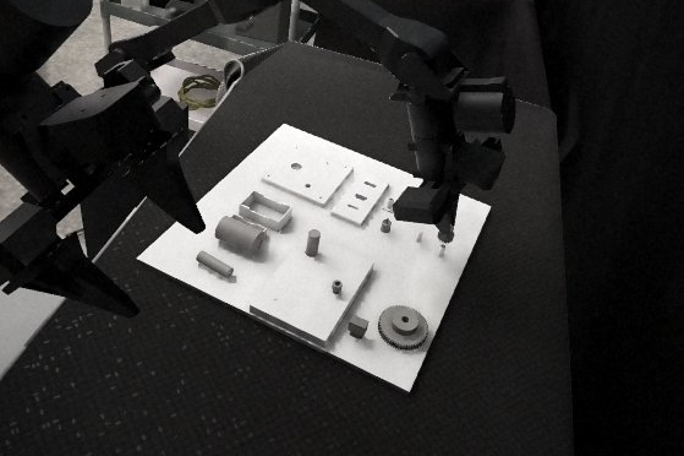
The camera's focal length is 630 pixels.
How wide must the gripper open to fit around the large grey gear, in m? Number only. 0.063
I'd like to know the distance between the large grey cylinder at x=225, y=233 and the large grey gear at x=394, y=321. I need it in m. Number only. 0.252
